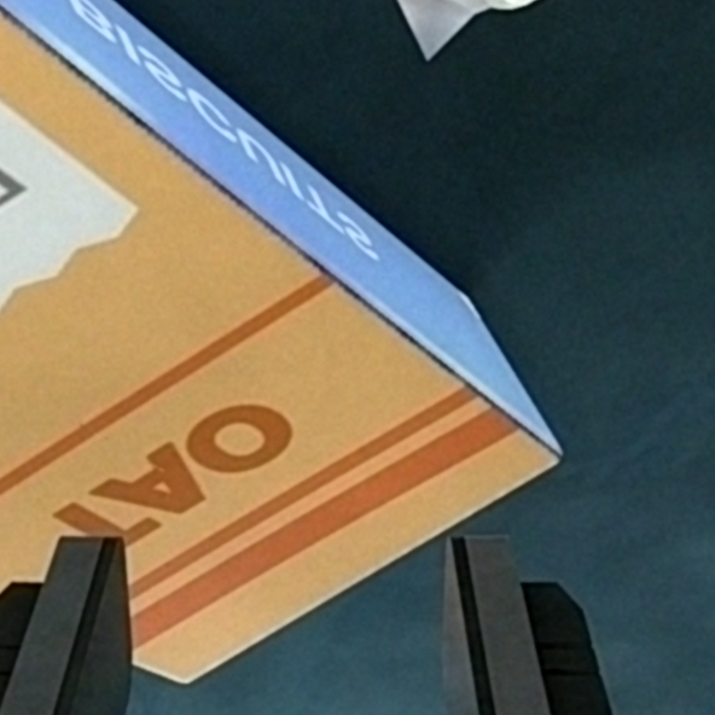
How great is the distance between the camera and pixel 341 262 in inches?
8.09

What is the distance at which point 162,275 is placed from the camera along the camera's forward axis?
0.192 metres

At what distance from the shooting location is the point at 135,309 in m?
0.196

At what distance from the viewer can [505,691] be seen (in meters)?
0.136

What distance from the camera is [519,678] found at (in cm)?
13.8

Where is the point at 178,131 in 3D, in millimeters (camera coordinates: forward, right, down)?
(180, -23, -29)

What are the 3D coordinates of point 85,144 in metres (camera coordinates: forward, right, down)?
(0.172, -0.033, -0.026)

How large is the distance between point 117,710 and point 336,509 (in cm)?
8.8

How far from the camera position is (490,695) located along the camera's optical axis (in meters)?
0.136

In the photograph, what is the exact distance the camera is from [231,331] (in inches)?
8.02

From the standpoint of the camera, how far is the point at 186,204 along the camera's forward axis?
18.3cm

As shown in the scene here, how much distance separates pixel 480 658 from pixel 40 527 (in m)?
0.110

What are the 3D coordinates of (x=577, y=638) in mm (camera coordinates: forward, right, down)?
(150, 23, 29)

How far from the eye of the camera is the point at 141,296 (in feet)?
0.638
